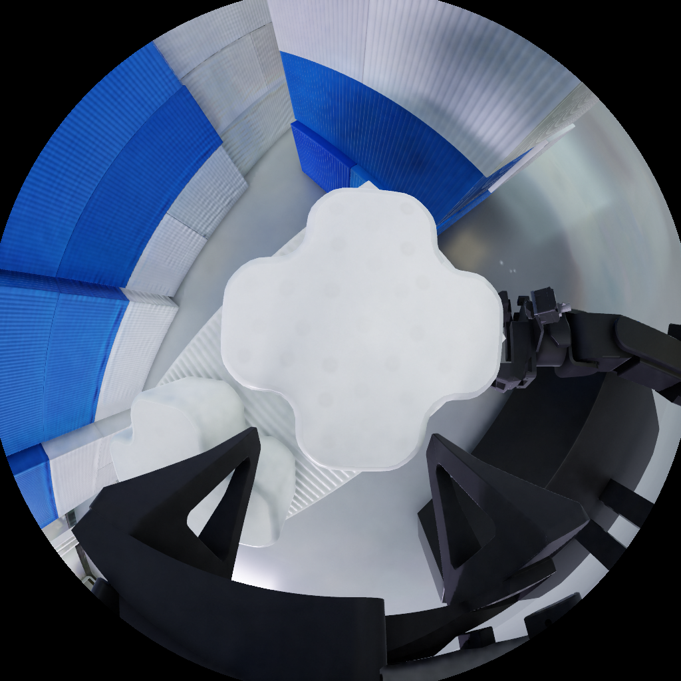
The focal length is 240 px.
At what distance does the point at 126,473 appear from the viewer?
10.3 cm

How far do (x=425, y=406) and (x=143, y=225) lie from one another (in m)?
0.443

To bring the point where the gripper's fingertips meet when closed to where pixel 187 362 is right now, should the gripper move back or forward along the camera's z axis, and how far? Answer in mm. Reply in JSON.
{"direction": "forward", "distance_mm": 46}

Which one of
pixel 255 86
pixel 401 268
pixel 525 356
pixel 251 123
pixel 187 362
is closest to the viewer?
pixel 401 268

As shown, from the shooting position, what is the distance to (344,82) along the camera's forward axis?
15.4cm

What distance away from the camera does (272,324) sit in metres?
0.097

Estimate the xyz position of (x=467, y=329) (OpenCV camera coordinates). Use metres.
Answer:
(0.055, -0.005, 0.096)

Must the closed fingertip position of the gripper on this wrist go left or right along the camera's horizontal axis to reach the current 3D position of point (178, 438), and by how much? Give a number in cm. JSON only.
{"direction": "left", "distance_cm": 8.6}

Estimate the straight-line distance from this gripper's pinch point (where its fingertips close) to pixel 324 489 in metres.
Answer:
0.077

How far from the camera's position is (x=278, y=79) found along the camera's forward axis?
275 millimetres

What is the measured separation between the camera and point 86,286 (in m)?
0.219

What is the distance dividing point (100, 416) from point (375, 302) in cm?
61.7

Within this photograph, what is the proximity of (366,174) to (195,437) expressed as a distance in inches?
14.14

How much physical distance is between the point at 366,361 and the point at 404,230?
5.8 cm

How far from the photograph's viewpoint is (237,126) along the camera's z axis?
310 mm

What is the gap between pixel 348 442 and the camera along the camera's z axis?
0.324 feet

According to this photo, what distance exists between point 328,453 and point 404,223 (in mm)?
105

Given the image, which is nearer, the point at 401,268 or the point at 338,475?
the point at 401,268

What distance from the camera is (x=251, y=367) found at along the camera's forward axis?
0.322 feet

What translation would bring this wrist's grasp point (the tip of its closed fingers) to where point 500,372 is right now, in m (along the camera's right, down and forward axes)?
(0.170, -0.014, 0.117)

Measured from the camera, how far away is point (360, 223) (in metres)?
0.095

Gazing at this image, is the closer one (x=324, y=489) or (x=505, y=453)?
(x=324, y=489)

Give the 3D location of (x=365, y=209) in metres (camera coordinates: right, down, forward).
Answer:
(0.011, -0.057, 0.095)

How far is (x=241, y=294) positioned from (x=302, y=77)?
32.9cm

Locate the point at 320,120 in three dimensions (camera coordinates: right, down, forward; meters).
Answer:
(-0.029, -0.319, 0.252)

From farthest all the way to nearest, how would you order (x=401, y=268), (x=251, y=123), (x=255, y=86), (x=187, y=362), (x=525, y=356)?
(x=251, y=123), (x=255, y=86), (x=525, y=356), (x=187, y=362), (x=401, y=268)

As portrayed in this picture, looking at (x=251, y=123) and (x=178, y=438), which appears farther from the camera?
(x=251, y=123)
